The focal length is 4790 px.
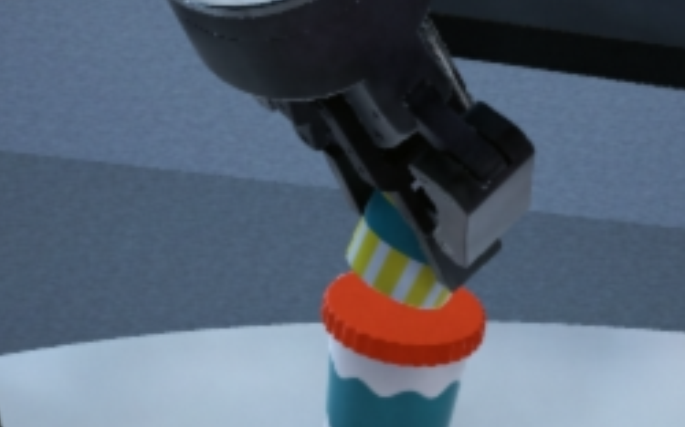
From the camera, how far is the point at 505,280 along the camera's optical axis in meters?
3.276

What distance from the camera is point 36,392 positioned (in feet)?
5.038

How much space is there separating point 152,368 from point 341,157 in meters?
0.149

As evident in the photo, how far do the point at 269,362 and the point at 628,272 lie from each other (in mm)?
1752

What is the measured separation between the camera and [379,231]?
1.448 m

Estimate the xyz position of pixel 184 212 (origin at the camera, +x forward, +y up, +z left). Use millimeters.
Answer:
(3302, 1, 109)

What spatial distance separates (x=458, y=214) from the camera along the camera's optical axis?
1351 millimetres

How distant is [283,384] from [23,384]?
8.6 centimetres

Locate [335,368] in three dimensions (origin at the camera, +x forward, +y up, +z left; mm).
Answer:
(1506, -49, 2)

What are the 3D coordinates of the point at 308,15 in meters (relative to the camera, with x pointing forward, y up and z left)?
(1.306, 0.054, 0.009)

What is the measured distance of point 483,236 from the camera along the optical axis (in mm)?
1381

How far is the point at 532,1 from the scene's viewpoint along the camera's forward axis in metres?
1.676

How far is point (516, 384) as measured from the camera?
1582 millimetres

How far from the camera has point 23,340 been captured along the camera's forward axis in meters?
3.115

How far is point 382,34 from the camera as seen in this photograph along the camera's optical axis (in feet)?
4.353

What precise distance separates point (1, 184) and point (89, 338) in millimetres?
211
